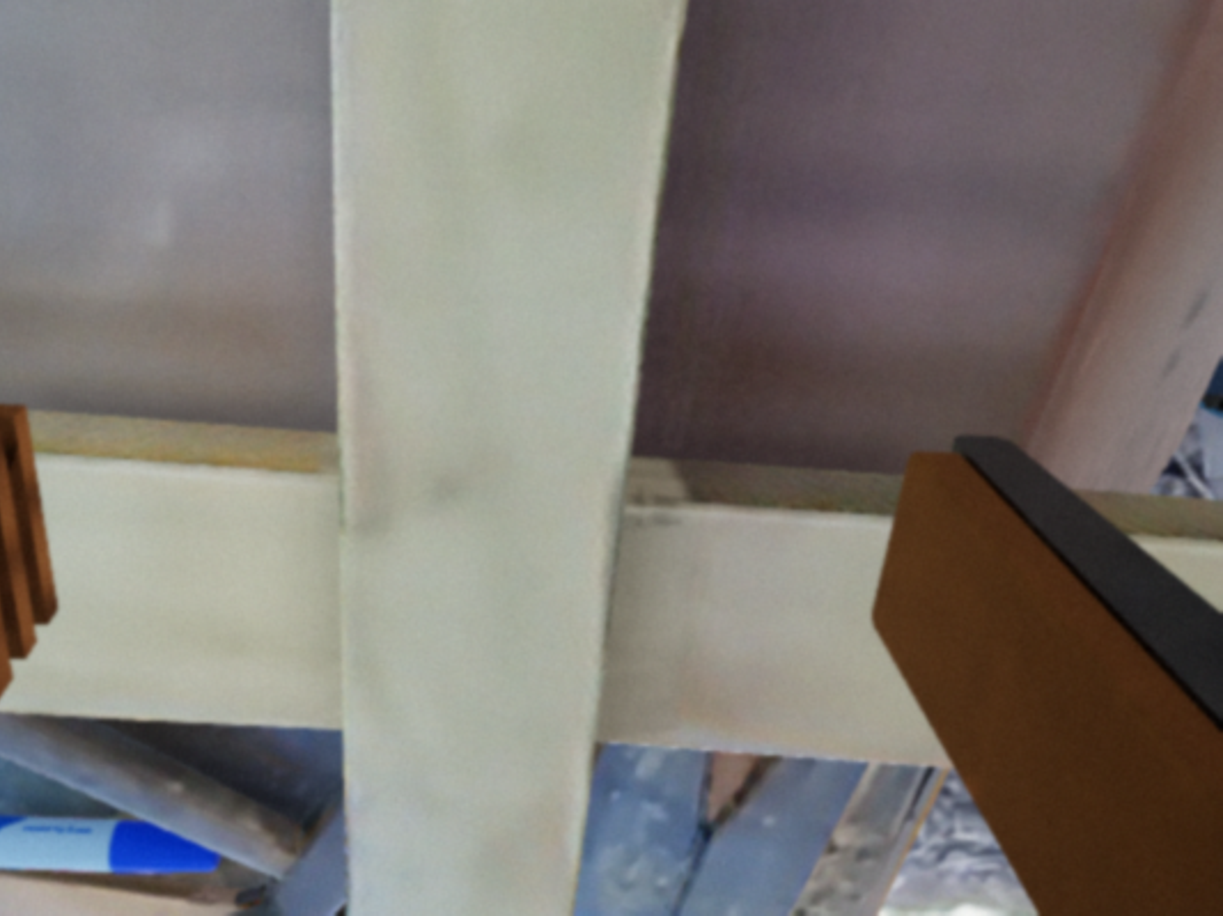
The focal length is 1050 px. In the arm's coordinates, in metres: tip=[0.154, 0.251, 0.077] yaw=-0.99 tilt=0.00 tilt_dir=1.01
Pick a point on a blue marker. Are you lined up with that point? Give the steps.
Blue marker: at (88, 843)
Where the gripper would land: (478, 302)
Offset right in the picture ≈ -0.140 m
Offset up in the picture ≈ -0.271 m
Picture right, in the arm's axes = (cos(yaw), sin(yaw)) = (cos(-0.99), sin(-0.99)) = (0.549, -0.836)
Picture up, in the arm's axes = (-sin(yaw), cos(yaw)) = (0.836, 0.549)
Move = offset right × picture right + offset up × picture up = -0.140 × (0.549, -0.836) + (-0.271) × (0.836, 0.549) = (-0.303, -0.032) m
Goal = tip + move = (0.154, 0.251) + (-0.303, -0.032) = (-0.149, 0.219) m
Length of the move = √((-0.303)² + (-0.032)²) = 0.305 m
Lined up (within 0.02 m)? 0.305 ≥ 0.02, so no
